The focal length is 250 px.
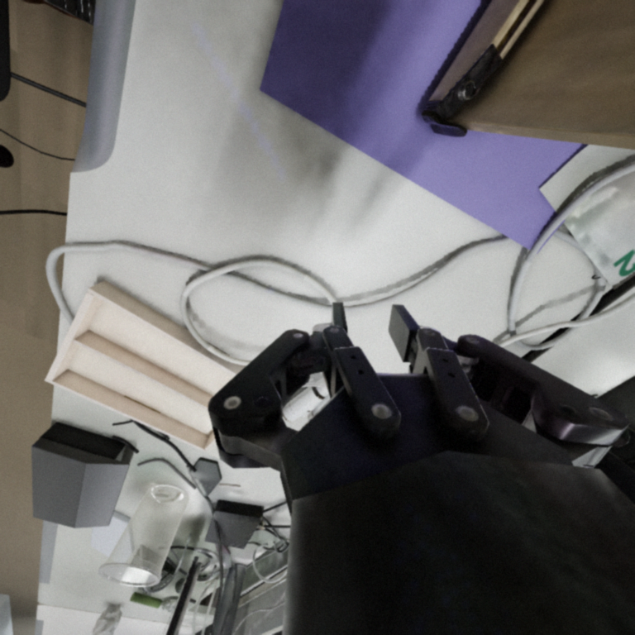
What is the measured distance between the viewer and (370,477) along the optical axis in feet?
0.151

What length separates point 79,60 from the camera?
0.736 m

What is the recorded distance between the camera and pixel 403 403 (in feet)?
0.283

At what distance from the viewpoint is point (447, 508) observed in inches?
1.43

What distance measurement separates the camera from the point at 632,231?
262mm

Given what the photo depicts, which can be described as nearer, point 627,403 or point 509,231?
point 509,231

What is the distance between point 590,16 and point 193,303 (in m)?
0.398

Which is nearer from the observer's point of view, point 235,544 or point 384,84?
point 384,84

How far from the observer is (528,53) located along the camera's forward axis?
162mm

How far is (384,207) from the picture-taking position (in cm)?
26.3

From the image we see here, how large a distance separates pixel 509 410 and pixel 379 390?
6.9 centimetres

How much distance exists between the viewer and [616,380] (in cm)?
37.7

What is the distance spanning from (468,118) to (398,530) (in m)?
0.259

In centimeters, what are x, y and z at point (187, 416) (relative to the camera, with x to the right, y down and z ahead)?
(-22.4, 17.0, 42.3)

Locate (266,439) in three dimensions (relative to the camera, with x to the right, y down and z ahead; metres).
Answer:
(-0.016, 0.039, 0.079)

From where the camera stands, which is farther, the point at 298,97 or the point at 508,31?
the point at 298,97

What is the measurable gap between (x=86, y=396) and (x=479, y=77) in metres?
0.573
